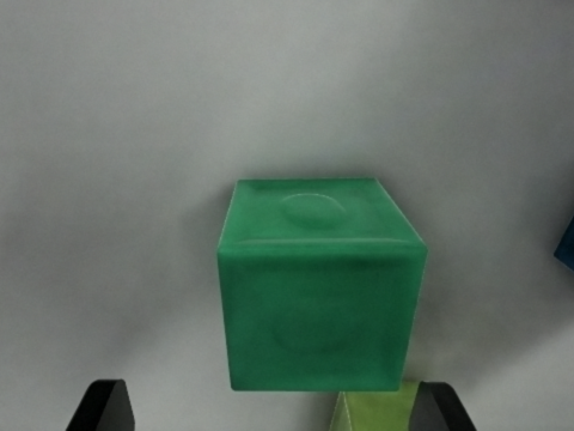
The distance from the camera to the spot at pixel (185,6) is 110 mm.
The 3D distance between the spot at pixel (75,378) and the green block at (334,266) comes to 175 mm.
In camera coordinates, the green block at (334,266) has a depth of 92 mm.
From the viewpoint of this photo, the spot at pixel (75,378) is 185 mm away.
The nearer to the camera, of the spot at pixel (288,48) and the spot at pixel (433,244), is the spot at pixel (288,48).
